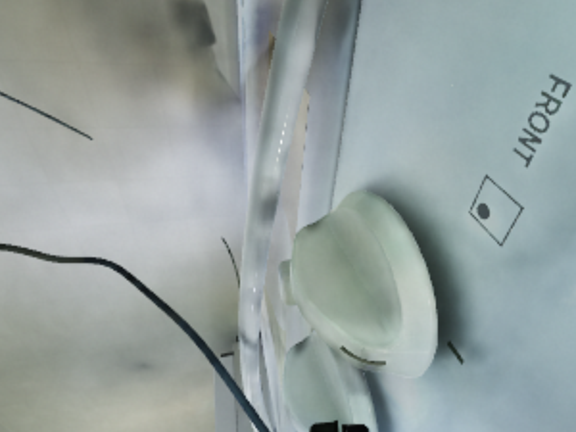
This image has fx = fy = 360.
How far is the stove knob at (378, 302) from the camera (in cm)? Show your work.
Actual size ≈ 5.4 cm
Edges: (318, 221), (426, 368)
Size in pixels = √((426 - 318)² + (368 - 221)²) = 182 px
Depth = focal length · actual size / size in pixels = 360 · 5.4 / 182 = 10.7 cm
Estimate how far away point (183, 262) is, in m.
1.210
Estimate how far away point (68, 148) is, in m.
0.880
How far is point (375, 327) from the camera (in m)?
0.091
